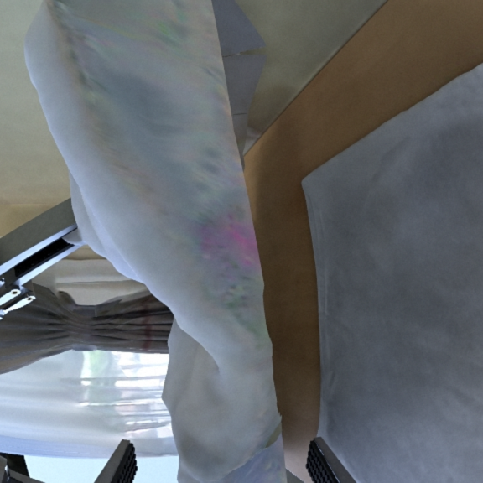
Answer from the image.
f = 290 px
Input: Is the spot at pixel (353, 231) to the gripper's left or to its right?
Output: right
Input: In the wrist-mounted camera's picture, how far above or below the tool's aim does the spot at pixel (353, 231) appear? In centimeters, please. Round it.
Output: up 14
Input: How much higher or lower than the tool line is the spot at pixel (433, 293), as seen by the wrist camera? In centimeters, please. Round it.
Output: up 8
Input: Looking at this frame, how far are the fingertips from the spot at pixel (337, 422)? In centimeters, please. Round it. Digits only.
Output: 19
Input: How far ahead along the tool axis is the spot at pixel (353, 231) from the TCP? In centimeters, please. Round it. Digits only.
Output: 11
Input: Could you estimate how far the spot at pixel (433, 293) is from the camera? In centimeters, please. Round it. Digits only.
Output: 17
